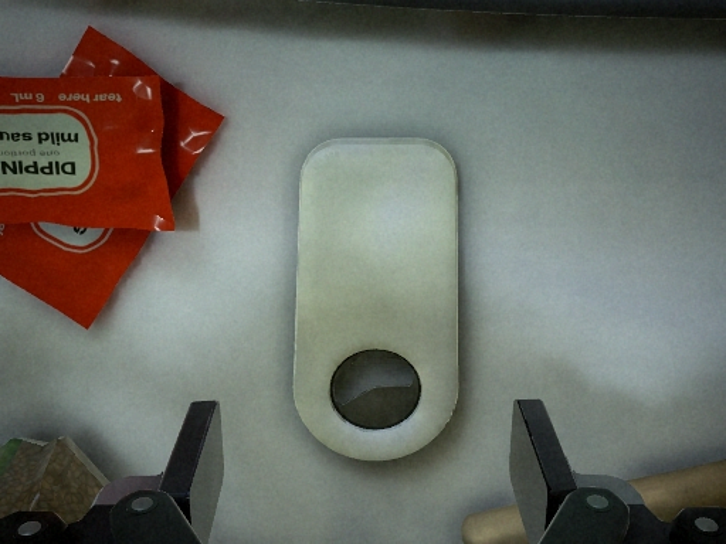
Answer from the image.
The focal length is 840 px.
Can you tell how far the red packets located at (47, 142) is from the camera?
Relative to the camera, the red packets located at (47, 142) sit at a depth of 22.6 cm.
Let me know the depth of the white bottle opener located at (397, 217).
The depth at the white bottle opener located at (397, 217) is 23.6 cm.
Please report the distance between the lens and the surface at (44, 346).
The surface at (44, 346) sits 26.0 cm from the camera.
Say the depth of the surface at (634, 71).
The distance between the camera and the surface at (634, 71) comes out to 23.0 cm.
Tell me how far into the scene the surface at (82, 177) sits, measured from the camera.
The depth of the surface at (82, 177) is 22.7 cm.
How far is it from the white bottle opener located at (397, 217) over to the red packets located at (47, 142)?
The 3D distance between the white bottle opener located at (397, 217) and the red packets located at (47, 142) comes to 9.7 cm.
